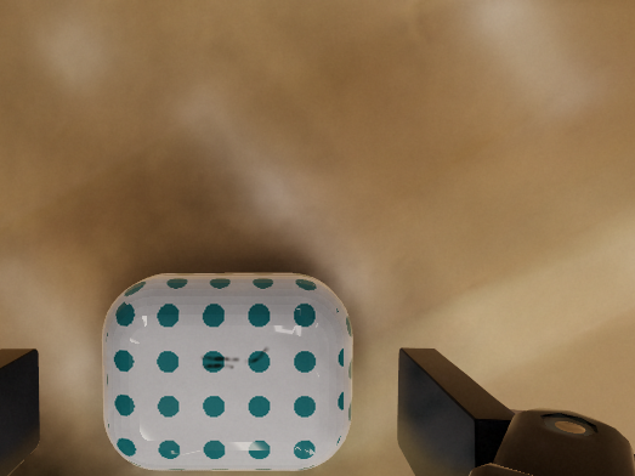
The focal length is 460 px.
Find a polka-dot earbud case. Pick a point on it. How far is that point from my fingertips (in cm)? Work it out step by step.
Where the fingertips would meet: pixel (220, 382), depth ≈ 10.9 cm
Polka-dot earbud case: pixel (219, 390), depth ≈ 10.4 cm
Forward = object depth − fingertip depth = 10.4 − 10.9 = -0.5 cm
Right of the fingertips ≈ 0.0 cm
Down from the fingertips ≈ 0.0 cm
Total distance = √(forward² + right² + down²) = √((-0.5)² + 0.0² + 0.0²) = 0.5 cm
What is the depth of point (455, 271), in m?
0.134
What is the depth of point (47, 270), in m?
0.134
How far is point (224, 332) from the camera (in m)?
0.103
